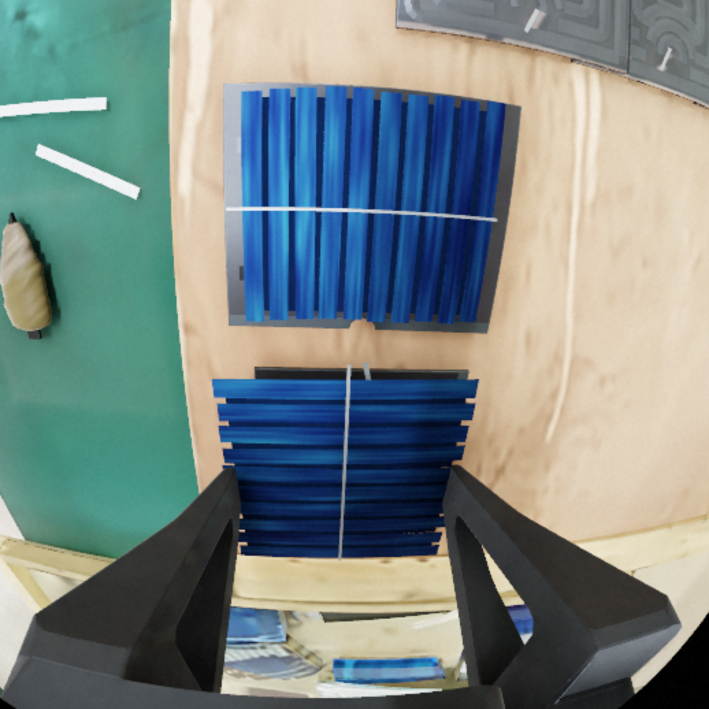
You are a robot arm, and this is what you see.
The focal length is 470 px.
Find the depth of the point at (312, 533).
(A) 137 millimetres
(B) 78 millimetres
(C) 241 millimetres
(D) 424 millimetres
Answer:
(A)
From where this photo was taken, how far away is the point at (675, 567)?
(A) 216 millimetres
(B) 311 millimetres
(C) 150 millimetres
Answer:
(B)
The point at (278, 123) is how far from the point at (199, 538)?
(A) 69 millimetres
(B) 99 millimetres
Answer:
(B)
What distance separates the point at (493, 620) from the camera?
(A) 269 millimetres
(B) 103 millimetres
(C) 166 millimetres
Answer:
(B)
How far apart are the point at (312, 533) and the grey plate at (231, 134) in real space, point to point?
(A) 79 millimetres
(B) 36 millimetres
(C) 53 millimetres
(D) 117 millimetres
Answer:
(D)
